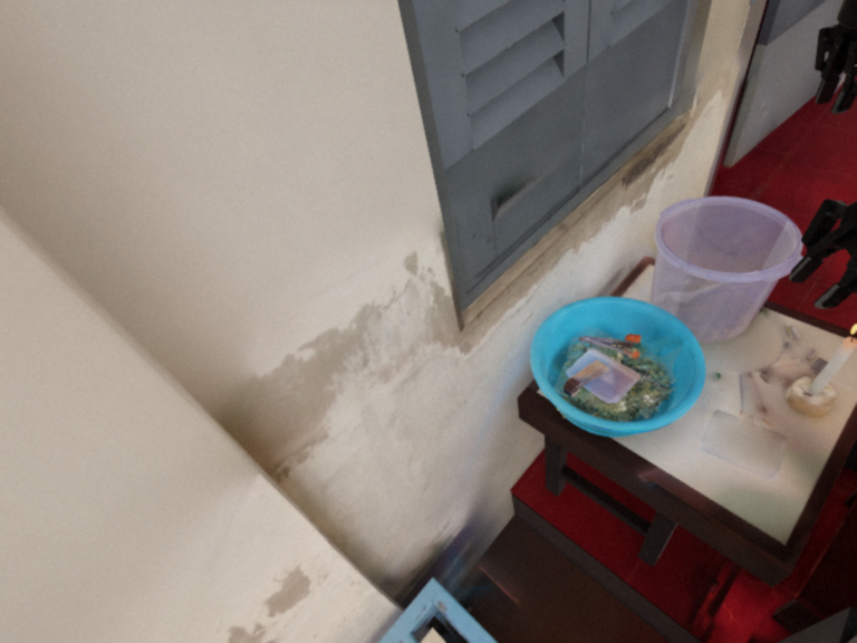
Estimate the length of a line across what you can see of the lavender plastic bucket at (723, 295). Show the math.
Real span ≈ 20.7 cm
Opposite edges: (659, 214), (767, 298)
Span in pixels = √((767 − 659)² + (298 − 214)²) = 137 px
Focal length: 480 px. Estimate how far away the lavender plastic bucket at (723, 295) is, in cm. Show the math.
Distance = focal length × real span / span in pixels = 480 × 20.7 / 137 = 72.5 cm
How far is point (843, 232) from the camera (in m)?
0.585
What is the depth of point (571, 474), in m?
1.026
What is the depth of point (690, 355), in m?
0.720
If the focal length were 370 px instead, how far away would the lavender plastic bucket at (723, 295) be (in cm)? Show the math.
Distance = focal length × real span / span in pixels = 370 × 20.7 / 137 = 55.9 cm
